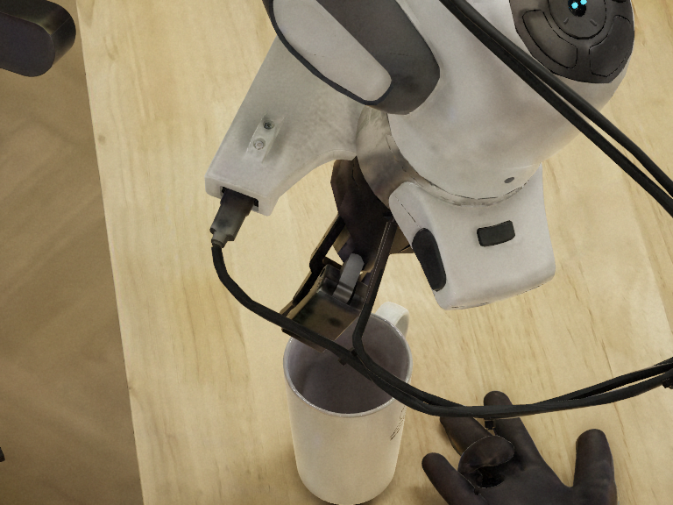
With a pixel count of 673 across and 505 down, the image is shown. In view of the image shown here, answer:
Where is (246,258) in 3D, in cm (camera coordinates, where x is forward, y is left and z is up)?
(166.0, 6.6, -0.4)

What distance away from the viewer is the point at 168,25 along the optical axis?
1796 millimetres

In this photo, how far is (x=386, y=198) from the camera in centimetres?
115.1

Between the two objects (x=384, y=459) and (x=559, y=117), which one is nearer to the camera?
(x=559, y=117)

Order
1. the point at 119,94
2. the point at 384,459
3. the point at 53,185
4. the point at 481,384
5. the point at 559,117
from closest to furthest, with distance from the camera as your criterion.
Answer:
the point at 559,117 → the point at 384,459 → the point at 481,384 → the point at 119,94 → the point at 53,185

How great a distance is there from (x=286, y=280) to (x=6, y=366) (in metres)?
0.836

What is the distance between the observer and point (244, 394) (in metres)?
1.588

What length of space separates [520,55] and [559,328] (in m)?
0.662

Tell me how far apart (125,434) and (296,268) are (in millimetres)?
757

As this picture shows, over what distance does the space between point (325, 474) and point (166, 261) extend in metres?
0.242

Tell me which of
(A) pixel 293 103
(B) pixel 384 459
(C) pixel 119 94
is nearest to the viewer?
(A) pixel 293 103

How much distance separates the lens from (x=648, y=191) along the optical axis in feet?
3.240

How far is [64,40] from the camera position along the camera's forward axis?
1119 mm

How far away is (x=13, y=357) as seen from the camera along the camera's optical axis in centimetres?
242.1

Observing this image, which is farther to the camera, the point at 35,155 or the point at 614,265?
the point at 35,155

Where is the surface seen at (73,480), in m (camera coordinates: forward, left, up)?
(2.330, 0.273, -0.236)

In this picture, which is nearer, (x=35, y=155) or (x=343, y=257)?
(x=343, y=257)

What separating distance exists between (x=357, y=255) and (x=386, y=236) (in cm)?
5.7

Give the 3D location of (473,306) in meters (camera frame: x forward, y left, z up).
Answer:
(1.142, -0.070, -0.027)

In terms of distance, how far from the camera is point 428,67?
104.6 cm

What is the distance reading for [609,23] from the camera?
3.381ft

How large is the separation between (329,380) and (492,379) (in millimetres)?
133

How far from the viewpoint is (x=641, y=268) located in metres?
1.655
